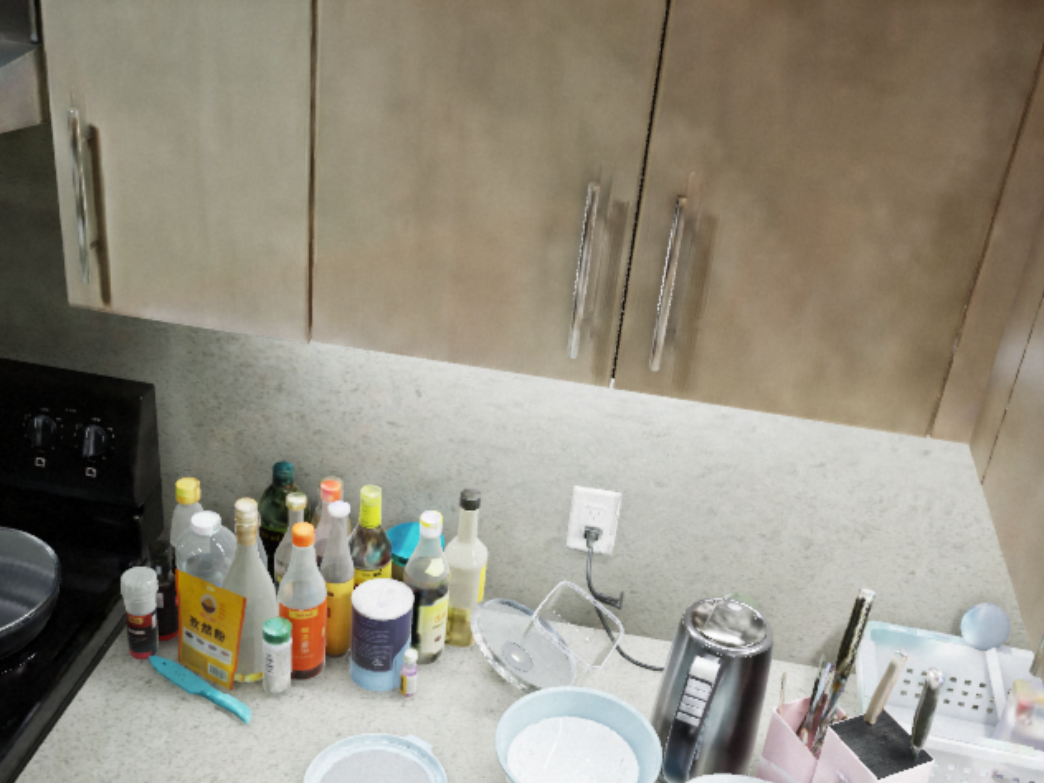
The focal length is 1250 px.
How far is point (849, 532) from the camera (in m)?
1.85
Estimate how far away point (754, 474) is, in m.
1.82
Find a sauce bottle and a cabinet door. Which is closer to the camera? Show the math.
Sauce bottle: pixel (294, 592), depth ≈ 175.0 cm
Cabinet door: pixel (820, 306), depth ≈ 138.2 cm
Comparison: 138.2 < 175.0
Closer to the camera: cabinet door
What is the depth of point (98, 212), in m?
1.45
